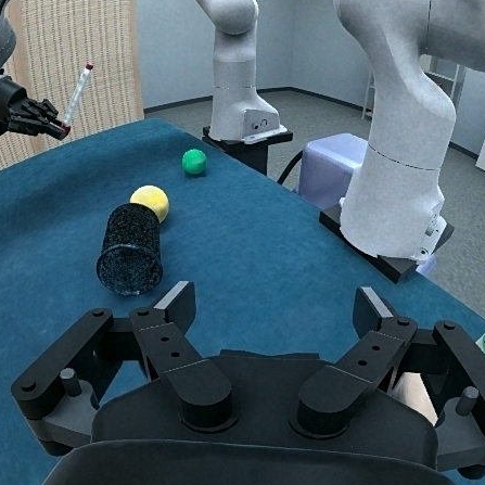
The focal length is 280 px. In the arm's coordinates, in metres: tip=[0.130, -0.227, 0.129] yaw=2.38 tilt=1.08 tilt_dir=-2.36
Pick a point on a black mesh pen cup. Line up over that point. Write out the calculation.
Black mesh pen cup: at (140, 235)
Where the gripper would land: (263, 391)
Offset right in the picture ≈ -0.157 m
Offset up in the picture ≈ 0.135 m
Picture right, in the arm's axes = (cos(yaw), sin(yaw)) = (cos(2.38), sin(2.38)) = (-0.724, 0.690)
Picture up, in the arm's axes = (-sin(yaw), cos(yaw)) = (-0.690, -0.724)
Move = offset right * picture right + offset up * picture up = -0.157 * (-0.724, 0.690) + 0.135 * (-0.690, -0.724) = (0.021, -0.206) m
New position = tip + move = (0.130, -0.227) + (0.021, -0.206) = (0.151, -0.433) m
Length of the move = sqrt(0.021^2 + (-0.206)^2) = 0.207 m
Lined up to begin with (within 0.02 m)? 0.207 >= 0.02, so no
